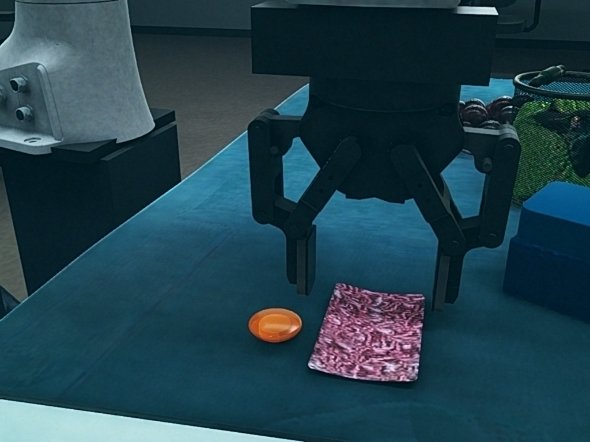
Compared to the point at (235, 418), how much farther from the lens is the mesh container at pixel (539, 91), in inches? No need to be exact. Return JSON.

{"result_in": 7}

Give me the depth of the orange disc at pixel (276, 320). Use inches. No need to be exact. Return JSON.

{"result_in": 14}

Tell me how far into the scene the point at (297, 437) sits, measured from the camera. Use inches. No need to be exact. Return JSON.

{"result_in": 11}

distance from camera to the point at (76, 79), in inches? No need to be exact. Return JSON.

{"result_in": 25}

